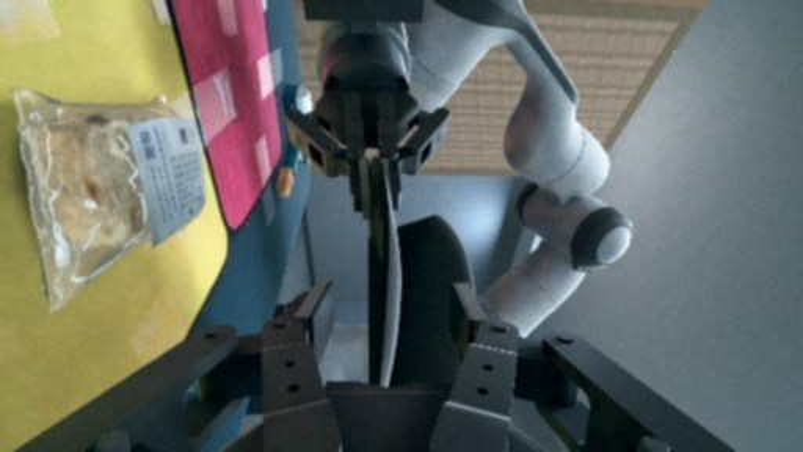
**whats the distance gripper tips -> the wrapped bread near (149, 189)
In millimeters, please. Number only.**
145

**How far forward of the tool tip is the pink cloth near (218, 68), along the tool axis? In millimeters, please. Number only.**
260

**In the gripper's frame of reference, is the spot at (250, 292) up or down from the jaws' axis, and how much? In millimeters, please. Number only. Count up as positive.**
-123

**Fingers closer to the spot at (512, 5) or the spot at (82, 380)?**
spot at (82, 380)

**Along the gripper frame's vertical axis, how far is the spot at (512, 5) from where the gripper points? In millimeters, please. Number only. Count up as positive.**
209

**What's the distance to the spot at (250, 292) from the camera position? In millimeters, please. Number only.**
480

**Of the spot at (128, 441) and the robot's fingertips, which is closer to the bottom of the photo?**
the spot at (128, 441)

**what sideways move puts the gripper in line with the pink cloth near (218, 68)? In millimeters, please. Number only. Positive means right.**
-188

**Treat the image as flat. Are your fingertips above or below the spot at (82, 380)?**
above

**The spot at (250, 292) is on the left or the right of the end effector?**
left

